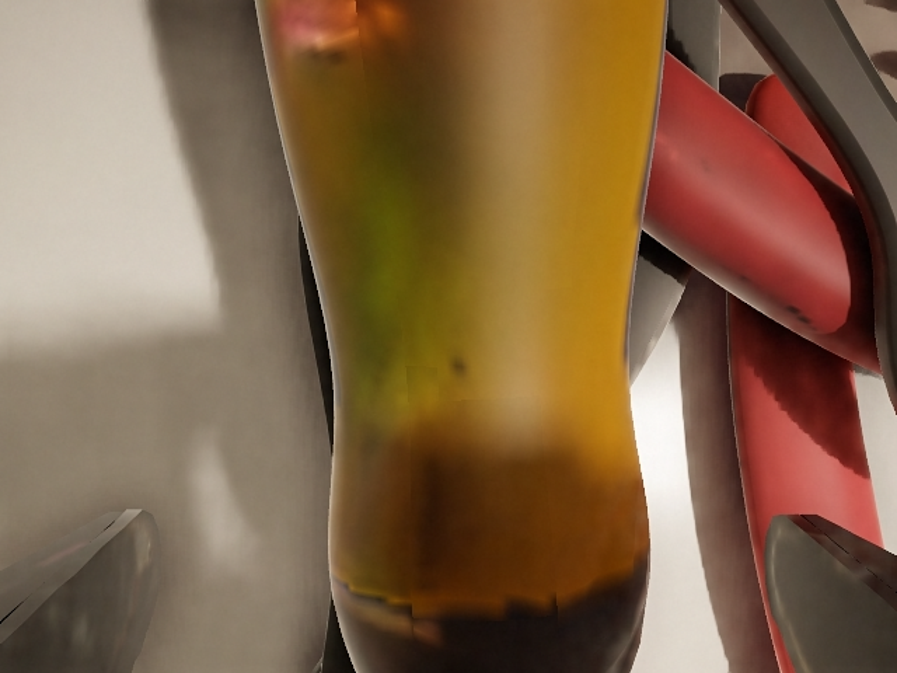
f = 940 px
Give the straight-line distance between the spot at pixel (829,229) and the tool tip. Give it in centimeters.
4.0 centimeters
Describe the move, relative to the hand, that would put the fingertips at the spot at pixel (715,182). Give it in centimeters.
2.1 centimeters right; 2.5 centimeters up; 1.5 centimeters forward
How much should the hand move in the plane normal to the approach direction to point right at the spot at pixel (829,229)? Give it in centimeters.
3.0 centimeters right; 2.1 centimeters up
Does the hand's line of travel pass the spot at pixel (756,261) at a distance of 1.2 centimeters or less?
no
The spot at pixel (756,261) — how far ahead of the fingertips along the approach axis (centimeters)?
1.4 centimeters
